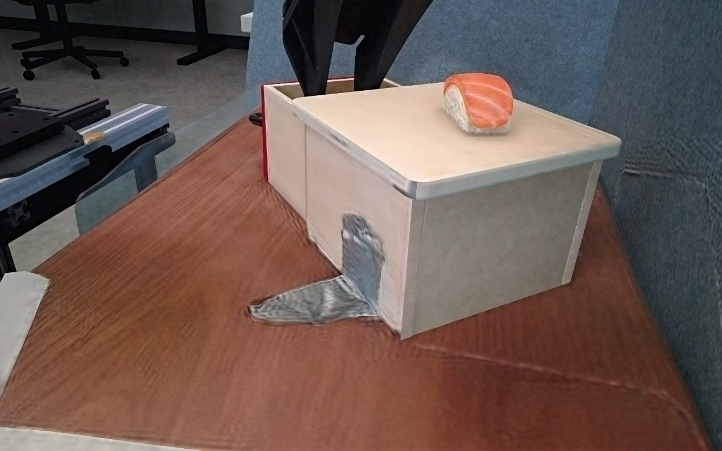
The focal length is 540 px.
The nearer to the camera, of the spot at column 132, row 292 and the spot at column 253, row 49, is the spot at column 132, row 292.
The nearer to the camera, of the spot at column 564, row 112 and the wooden drawer box seen at column 468, row 244, is the wooden drawer box seen at column 468, row 244.
The nearer to the camera, of the spot at column 703, row 76 and the spot at column 489, row 385, is the spot at column 489, row 385.
The nearer to the camera, of the spot at column 616, row 424 and the spot at column 351, row 348, is the spot at column 616, row 424.
